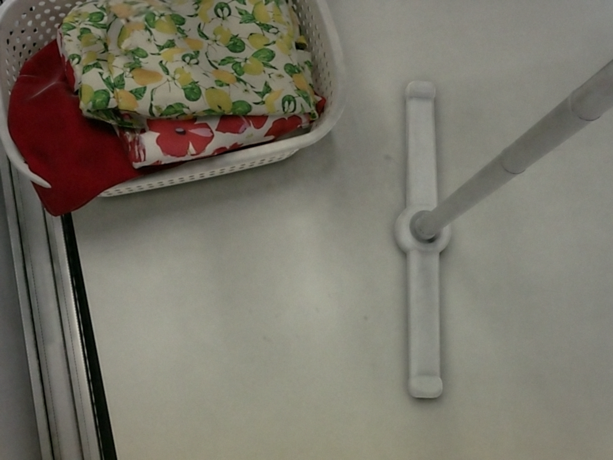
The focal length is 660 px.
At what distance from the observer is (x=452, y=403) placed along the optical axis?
0.707 metres

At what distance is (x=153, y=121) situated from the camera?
0.635 m

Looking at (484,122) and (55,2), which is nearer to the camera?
(55,2)

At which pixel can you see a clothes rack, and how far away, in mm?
(433,235), 721 mm

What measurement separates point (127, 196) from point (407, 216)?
0.312 meters

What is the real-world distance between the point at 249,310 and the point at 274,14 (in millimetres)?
321

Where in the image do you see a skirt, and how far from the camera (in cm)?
[151, 52], 64.9 cm

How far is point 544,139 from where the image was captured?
448mm

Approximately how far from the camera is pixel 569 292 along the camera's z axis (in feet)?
2.474

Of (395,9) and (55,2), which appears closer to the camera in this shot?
(55,2)

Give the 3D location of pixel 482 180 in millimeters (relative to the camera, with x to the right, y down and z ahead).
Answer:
(147, -41, 549)

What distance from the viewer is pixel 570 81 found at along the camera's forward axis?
827 mm

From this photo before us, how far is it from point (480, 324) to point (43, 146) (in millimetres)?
492

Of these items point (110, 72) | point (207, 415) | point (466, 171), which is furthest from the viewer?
point (466, 171)

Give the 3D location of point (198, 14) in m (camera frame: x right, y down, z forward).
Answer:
(-0.116, -0.232, 0.708)

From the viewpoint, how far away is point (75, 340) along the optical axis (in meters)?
0.732

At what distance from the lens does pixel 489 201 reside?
30.43 inches

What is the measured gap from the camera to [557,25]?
84.7cm

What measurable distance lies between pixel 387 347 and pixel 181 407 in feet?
0.746
